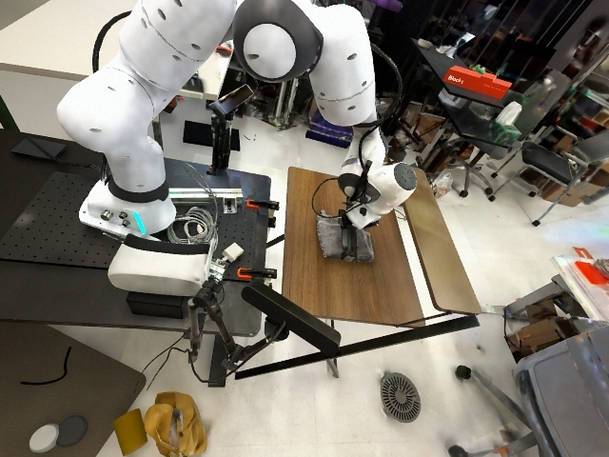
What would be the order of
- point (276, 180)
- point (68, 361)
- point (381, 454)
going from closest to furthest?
1. point (68, 361)
2. point (381, 454)
3. point (276, 180)

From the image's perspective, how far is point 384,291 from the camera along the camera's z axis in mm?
912

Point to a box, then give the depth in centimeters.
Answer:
(136, 303), 62.4 centimeters

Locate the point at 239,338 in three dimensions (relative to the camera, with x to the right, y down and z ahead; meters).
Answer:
(-0.315, 0.532, 1.388)

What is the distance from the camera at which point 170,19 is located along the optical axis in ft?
1.264

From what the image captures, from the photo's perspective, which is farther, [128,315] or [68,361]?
[68,361]

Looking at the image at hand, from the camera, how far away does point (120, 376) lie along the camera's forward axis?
117.0cm

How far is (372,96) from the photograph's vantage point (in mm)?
508

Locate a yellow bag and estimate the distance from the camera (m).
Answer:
(187, 444), 0.957 m

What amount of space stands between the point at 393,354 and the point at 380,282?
0.831 metres

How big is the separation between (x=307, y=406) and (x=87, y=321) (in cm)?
100.6

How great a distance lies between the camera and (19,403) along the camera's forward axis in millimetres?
1043

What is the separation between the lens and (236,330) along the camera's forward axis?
0.711 meters

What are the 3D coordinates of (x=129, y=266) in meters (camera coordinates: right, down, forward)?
(-0.349, 0.075, 0.573)

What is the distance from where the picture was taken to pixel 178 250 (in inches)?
24.43

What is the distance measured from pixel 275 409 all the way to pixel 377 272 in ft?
2.603

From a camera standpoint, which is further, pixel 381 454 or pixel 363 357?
pixel 363 357

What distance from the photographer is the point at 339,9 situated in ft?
1.361

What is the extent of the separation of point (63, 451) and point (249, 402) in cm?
64.9
